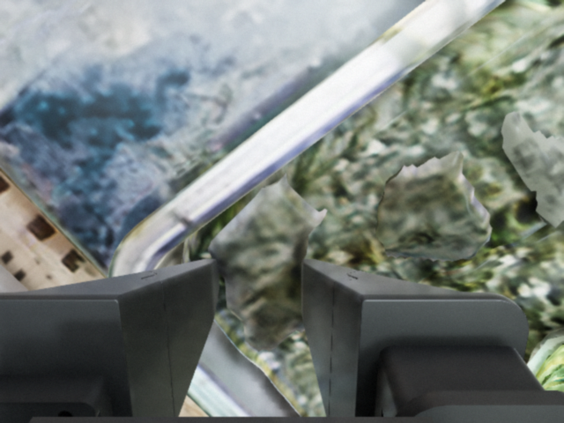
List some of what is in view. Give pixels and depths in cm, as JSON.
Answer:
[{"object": "silver metal tray", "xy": [418, 39], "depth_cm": 15.6}, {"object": "seaweed scrap", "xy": [248, 248], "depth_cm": 15.3}]

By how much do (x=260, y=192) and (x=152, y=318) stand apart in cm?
5.9

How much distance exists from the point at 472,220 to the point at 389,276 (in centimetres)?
4.3

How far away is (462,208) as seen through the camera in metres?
0.179

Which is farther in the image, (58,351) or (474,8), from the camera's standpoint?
(474,8)

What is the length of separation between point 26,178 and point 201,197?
0.088 metres

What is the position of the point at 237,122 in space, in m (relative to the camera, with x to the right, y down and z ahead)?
(-0.018, -0.035, 0.202)

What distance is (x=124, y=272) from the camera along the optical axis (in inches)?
7.12

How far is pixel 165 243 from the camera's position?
6.99 inches

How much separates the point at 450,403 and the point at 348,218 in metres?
0.124

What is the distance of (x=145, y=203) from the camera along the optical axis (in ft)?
0.701

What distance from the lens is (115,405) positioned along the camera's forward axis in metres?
0.092

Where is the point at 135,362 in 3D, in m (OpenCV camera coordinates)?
(-0.027, 0.028, 0.093)

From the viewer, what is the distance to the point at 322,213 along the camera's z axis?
0.496ft

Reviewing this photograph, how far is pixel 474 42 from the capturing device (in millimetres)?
166

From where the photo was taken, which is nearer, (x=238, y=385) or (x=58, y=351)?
(x=58, y=351)

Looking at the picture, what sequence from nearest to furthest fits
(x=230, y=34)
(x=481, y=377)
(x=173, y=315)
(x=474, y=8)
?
(x=481, y=377)
(x=173, y=315)
(x=474, y=8)
(x=230, y=34)

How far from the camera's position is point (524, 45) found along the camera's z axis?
15.8cm
